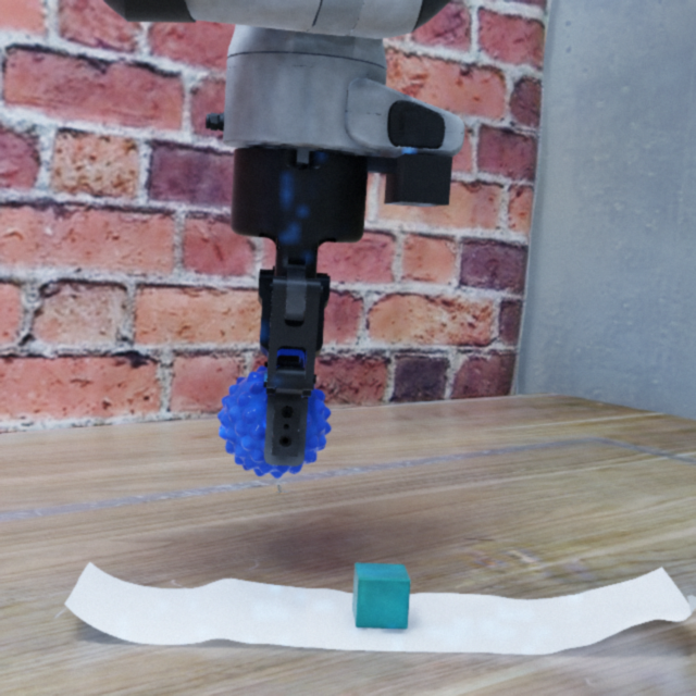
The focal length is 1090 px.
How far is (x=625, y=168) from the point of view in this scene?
137.1cm

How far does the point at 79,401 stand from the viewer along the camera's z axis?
1.04 metres

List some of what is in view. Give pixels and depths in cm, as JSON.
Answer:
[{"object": "small green cube", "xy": [373, 607], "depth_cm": 54.1}, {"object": "white paper strip", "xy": [567, 617], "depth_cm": 57.4}]

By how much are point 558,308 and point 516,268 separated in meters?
0.11

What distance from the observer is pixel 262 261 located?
1.16 m

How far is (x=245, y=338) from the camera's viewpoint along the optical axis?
115.6cm

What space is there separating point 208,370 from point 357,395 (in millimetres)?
213

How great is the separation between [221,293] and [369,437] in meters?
0.22

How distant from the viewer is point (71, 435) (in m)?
0.99

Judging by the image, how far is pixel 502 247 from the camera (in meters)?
1.37

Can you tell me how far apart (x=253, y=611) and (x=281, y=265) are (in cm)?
17.8

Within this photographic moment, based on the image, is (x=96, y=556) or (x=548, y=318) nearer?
(x=96, y=556)

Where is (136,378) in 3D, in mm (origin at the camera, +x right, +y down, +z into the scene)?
(-208, 30, 1075)

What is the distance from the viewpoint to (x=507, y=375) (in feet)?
4.67

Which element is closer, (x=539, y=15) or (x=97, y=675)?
(x=97, y=675)

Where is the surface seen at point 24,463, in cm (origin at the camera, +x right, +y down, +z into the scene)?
(-25.8, 9.2, 87.1)

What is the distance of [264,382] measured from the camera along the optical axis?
0.58m

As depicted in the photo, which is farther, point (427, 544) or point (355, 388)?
point (355, 388)
